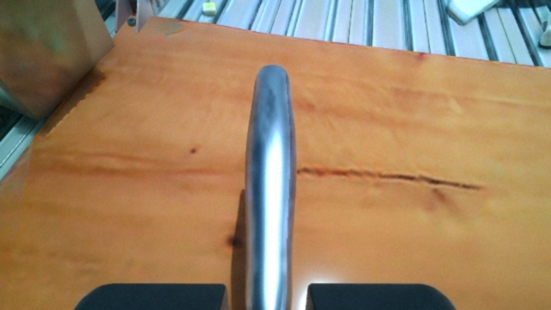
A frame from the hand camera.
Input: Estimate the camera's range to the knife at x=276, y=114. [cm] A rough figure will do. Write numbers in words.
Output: fourteen centimetres
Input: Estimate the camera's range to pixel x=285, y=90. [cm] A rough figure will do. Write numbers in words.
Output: fifteen centimetres
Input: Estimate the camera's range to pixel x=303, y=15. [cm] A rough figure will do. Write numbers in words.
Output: forty centimetres
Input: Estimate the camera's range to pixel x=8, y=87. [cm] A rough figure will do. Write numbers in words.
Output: twenty-six centimetres
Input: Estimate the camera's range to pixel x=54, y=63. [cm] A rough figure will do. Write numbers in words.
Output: twenty-nine centimetres
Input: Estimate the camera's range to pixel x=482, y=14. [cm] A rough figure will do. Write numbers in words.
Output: forty centimetres
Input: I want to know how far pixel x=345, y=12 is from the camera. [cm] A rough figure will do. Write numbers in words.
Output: forty centimetres
